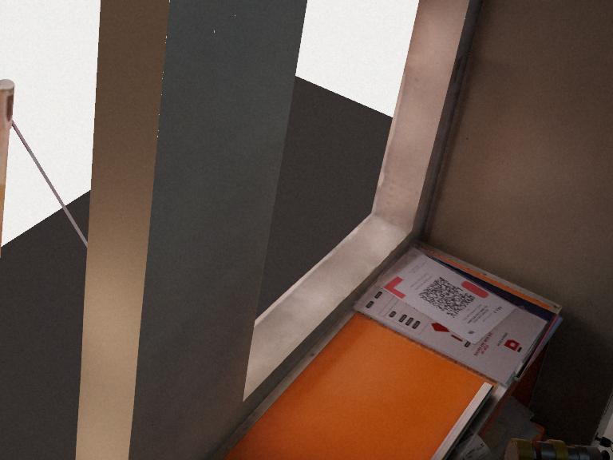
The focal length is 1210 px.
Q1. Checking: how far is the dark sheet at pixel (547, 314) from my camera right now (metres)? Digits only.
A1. 2.19

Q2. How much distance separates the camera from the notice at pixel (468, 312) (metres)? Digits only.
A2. 2.15

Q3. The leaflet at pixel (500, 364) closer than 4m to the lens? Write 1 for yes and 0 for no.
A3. 1

